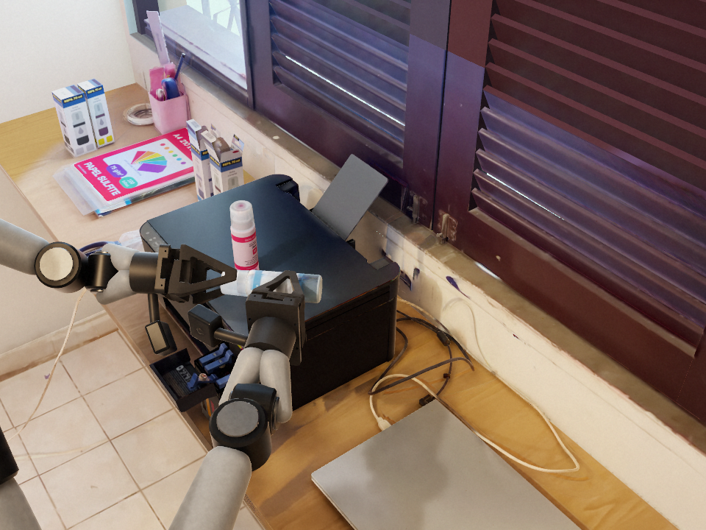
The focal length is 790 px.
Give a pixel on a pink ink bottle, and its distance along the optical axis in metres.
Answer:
[244,244], 1.190 metres

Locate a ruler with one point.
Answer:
(165, 59)

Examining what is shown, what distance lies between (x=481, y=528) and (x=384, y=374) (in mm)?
322

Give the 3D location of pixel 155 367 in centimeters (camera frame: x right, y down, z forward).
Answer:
(-29.0, 15.1, 115.0)

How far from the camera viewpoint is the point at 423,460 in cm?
116.8

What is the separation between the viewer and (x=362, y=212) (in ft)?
4.430

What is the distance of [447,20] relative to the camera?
1.164 metres

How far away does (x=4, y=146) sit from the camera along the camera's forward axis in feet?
6.317

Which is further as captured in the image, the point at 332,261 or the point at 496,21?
the point at 332,261

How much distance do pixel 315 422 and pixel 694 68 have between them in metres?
0.728

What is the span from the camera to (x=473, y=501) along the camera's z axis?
111.4cm

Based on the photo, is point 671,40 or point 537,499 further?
point 537,499

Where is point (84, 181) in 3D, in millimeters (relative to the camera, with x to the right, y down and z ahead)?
(-610, -190, 1778)

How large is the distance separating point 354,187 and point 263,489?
0.532 meters

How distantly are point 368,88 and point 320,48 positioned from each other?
0.145 meters

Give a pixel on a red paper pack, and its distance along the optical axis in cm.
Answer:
(114, 187), 175.1 cm

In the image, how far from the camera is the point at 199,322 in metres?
0.971

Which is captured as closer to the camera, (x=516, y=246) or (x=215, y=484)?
(x=215, y=484)

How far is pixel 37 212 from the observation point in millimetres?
1709

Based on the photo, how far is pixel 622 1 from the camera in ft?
3.104

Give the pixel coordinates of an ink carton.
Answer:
(226, 155)
